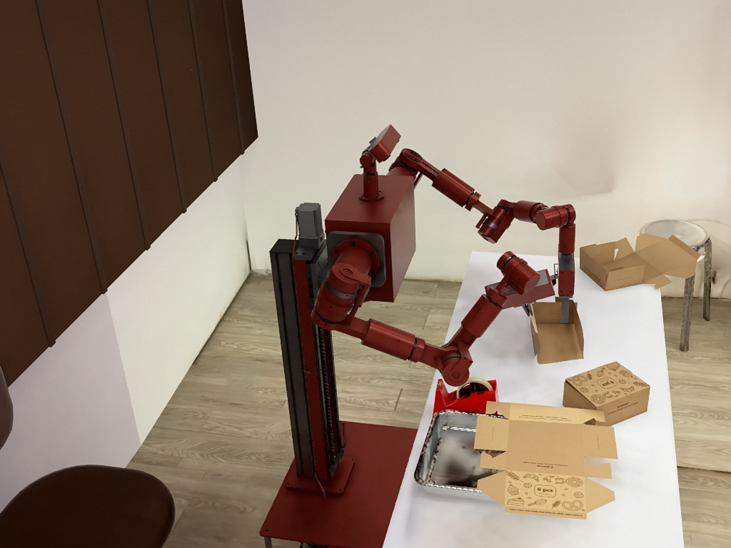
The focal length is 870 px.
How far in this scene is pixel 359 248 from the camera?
6.996ft

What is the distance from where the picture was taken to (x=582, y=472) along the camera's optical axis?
1.840 m

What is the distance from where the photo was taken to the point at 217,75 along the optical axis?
3.767 m

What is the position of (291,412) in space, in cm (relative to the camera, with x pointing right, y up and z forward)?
(-22.4, -42.2, 265.5)

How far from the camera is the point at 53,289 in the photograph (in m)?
2.694

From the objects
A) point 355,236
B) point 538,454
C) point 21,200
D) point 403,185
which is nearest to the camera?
point 538,454

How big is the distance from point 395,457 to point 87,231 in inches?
49.15

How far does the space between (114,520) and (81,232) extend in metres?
0.946

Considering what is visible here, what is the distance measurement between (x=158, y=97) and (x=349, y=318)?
1.643 metres

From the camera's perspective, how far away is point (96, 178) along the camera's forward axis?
113.72 inches

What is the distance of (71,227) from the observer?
276.6 cm

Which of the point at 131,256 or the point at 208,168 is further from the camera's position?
the point at 208,168

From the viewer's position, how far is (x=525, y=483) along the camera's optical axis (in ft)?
5.944

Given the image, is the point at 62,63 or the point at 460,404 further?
the point at 62,63

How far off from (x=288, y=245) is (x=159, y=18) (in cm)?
130.6

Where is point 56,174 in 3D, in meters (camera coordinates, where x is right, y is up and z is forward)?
(-0.944, 0.304, 2.664)

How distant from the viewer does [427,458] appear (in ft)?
6.616

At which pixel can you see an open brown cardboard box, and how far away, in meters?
[615,272], 2.648 meters
